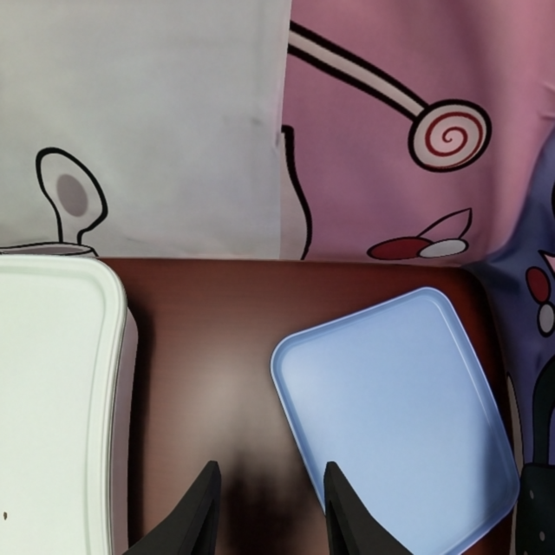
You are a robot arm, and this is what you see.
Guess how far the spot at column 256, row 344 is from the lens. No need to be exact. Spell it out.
twenty-seven centimetres
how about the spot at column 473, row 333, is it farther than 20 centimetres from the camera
yes
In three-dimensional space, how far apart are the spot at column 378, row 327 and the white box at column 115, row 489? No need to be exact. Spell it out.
twenty-nine centimetres
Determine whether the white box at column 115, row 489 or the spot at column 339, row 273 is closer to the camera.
the white box at column 115, row 489
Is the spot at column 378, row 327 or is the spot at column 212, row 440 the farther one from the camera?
the spot at column 378, row 327
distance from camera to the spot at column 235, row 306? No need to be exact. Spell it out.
twenty-nine centimetres
